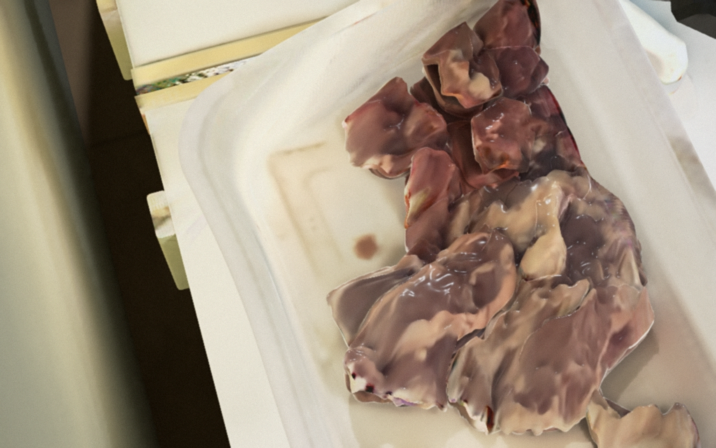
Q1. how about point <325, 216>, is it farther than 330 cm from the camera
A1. no

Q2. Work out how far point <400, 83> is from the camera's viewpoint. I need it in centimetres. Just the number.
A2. 188

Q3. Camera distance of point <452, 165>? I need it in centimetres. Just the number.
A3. 185

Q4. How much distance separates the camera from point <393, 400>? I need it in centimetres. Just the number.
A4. 182

